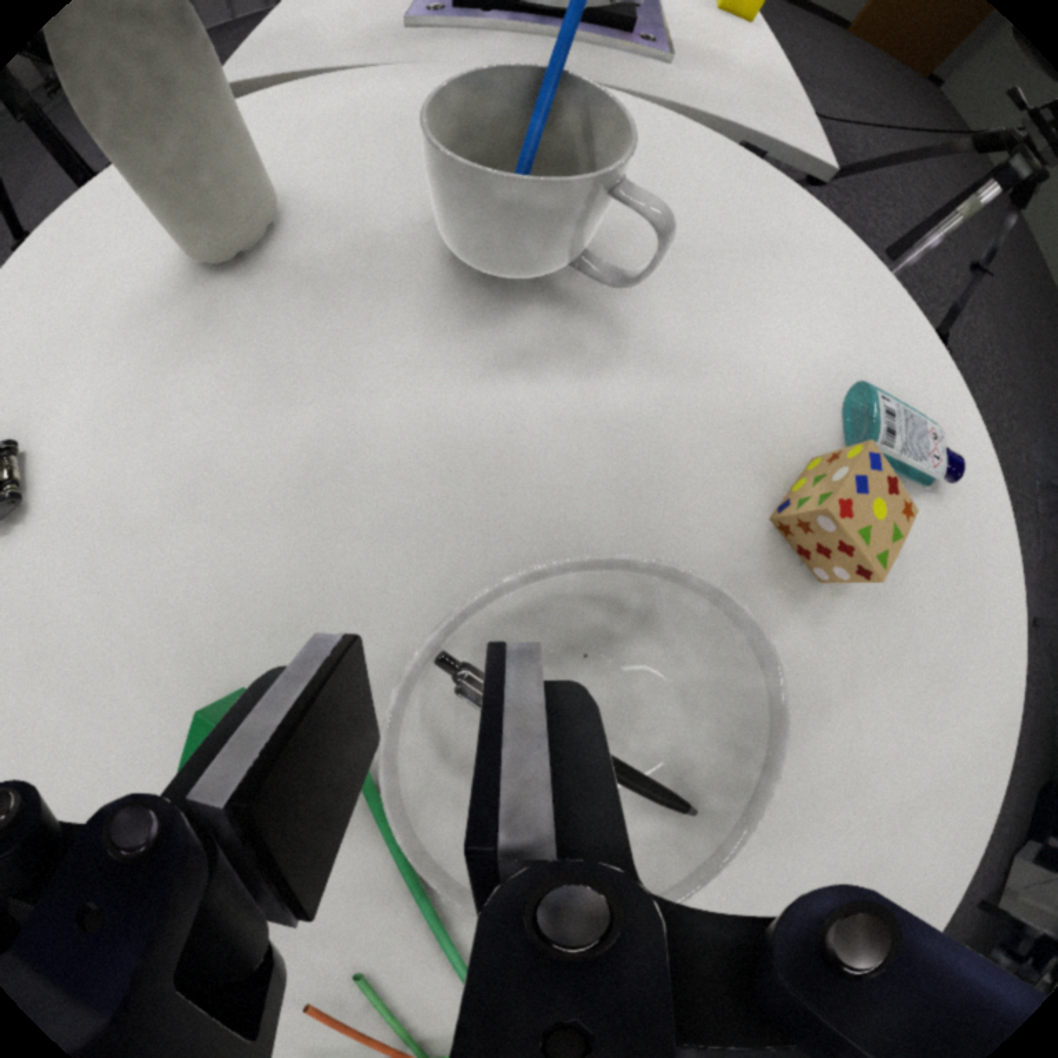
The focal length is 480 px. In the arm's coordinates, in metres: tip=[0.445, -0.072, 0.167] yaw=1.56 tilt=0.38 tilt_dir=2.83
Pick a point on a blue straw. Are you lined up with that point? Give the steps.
Blue straw: pixel (565, 35)
Spot straight below the gripper: (451, 631)
Gap right in the picture: about 0.036 m
Gap up in the picture: about 0.253 m
Picture right, in the arm's axes = (cos(yaw), sin(yaw)) = (cos(1.56), sin(1.56)) = (0.011, 1.000)
Picture up, in the arm's axes = (-sin(yaw), cos(yaw)) = (-1.000, 0.011)
Move = gap right * picture right + gap up * picture up = 0.036 * (0.011, 1.000) + 0.253 * (-1.000, 0.011) = (-0.253, 0.039) m
New position = tip + move = (0.445, -0.072) + (-0.253, 0.039) = (0.192, -0.033) m
Distance to move = sqrt((-0.253)^2 + 0.039^2) = 0.256 m
Lined up (within 0.02 m)? 0.256 >= 0.02, so no
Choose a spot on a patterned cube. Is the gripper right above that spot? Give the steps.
Patterned cube: pixel (830, 520)
Spot straight below the gripper: (451, 631)
Gap right in the picture: about 0.174 m
Gap up in the picture: about 0.041 m
Picture right, in the arm's axes = (cos(yaw), sin(yaw)) = (cos(1.56), sin(1.56)) = (0.011, 1.000)
Picture up, in the arm's axes = (-sin(yaw), cos(yaw)) = (-1.000, 0.011)
Move = gap right * picture right + gap up * picture up = 0.174 * (0.011, 1.000) + 0.041 * (-1.000, 0.011) = (-0.039, 0.174) m
New position = tip + move = (0.445, -0.072) + (-0.039, 0.174) = (0.406, 0.102) m
Distance to move = sqrt((-0.039)^2 + 0.174^2) = 0.178 m
Lined up (within 0.02 m)? 0.178 >= 0.02, so no
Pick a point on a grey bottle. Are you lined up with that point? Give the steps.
Grey bottle: pixel (208, 149)
Spot straight below the gripper: (451, 631)
Gap right in the picture: about -0.130 m
Gap up in the picture: about 0.212 m
Picture right, in the arm's axes = (cos(yaw), sin(yaw)) = (cos(1.56), sin(1.56)) = (0.011, 1.000)
Picture up, in the arm's axes = (-sin(yaw), cos(yaw)) = (-1.000, 0.011)
Move = gap right * picture right + gap up * picture up = -0.130 * (0.011, 1.000) + 0.212 * (-1.000, 0.011) = (-0.213, -0.128) m
New position = tip + move = (0.445, -0.072) + (-0.213, -0.128) = (0.232, -0.200) m
Distance to move = sqrt((-0.213)^2 + (-0.128)^2) = 0.249 m
Lined up (within 0.02 m)? 0.249 >= 0.02, so no
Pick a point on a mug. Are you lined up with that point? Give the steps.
Mug: pixel (517, 215)
Spot straight below the gripper: (451, 631)
Gap right in the picture: about 0.020 m
Gap up in the picture: about 0.160 m
Picture right, in the arm's axes = (cos(yaw), sin(yaw)) = (cos(1.56), sin(1.56)) = (0.011, 1.000)
Picture up, in the arm's axes = (-sin(yaw), cos(yaw)) = (-1.000, 0.011)
Move = gap right * picture right + gap up * picture up = 0.020 * (0.011, 1.000) + 0.160 * (-1.000, 0.011) = (-0.160, 0.022) m
New position = tip + move = (0.445, -0.072) + (-0.160, 0.022) = (0.285, -0.050) m
Distance to move = sqrt((-0.160)^2 + 0.022^2) = 0.162 m
Lined up (within 0.02 m)? 0.162 >= 0.02, so no
